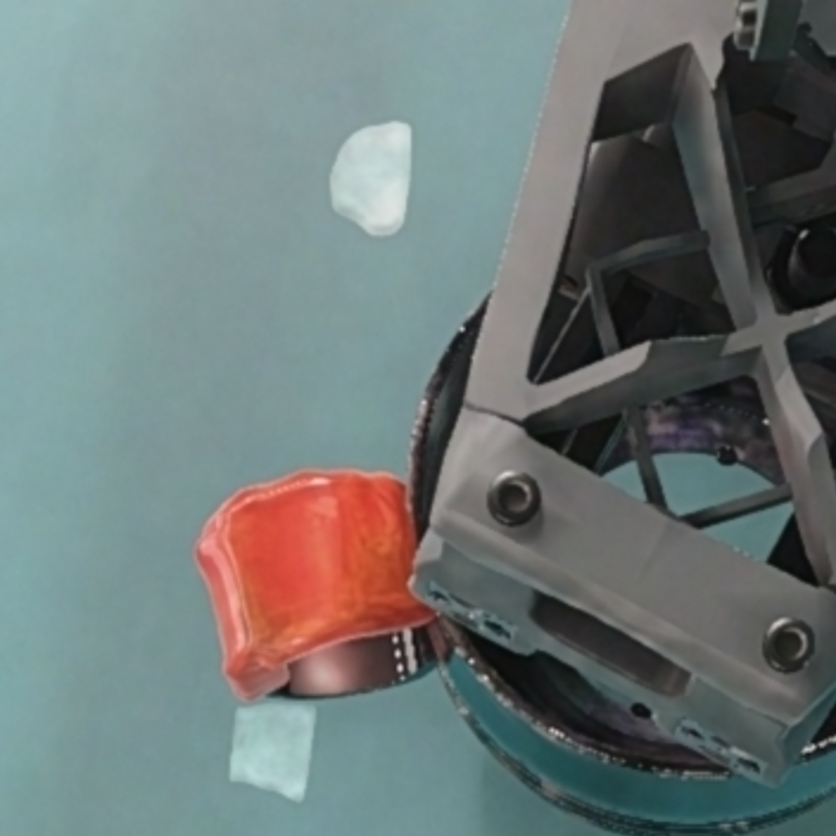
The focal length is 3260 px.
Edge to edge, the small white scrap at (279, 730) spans 1.2 cm.
